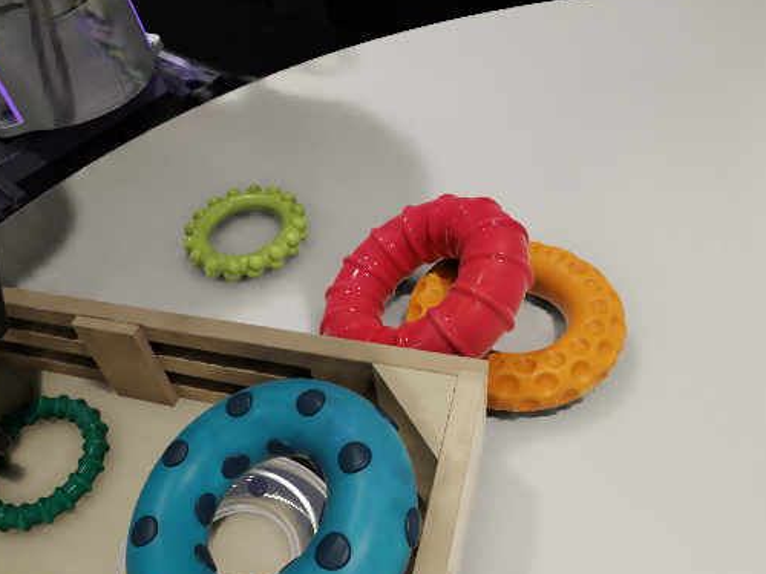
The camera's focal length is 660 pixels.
between the light green ring at column 215, row 262 and the blue ring at column 198, row 476 which is further from camera
Answer: The light green ring
So how far away from us is the orange ring at column 579, row 294 in this picture?
Answer: About 27.0 cm
Checking: how far is the red ring at column 478, row 233 from the light green ring at column 215, row 262?
Answer: About 14.0 cm
Looking at the picture, what's the actual width of the light green ring at column 215, row 262?
Answer: About 6.7 cm
